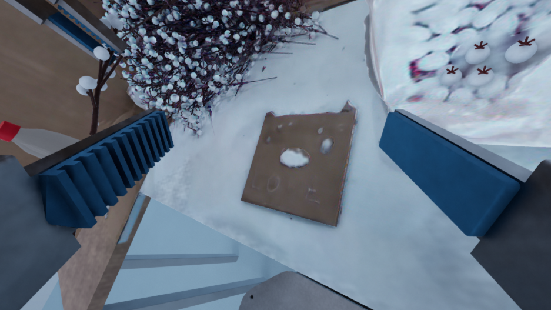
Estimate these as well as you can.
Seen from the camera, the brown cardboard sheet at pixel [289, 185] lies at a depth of 10.4 in.
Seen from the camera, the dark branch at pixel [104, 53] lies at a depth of 6.7 in.
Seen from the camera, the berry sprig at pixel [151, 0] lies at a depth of 14.6 in.
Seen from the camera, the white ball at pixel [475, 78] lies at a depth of 6.3 in.
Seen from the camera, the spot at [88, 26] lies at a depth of 7.1 in.
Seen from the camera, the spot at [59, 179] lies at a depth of 1.7 in.
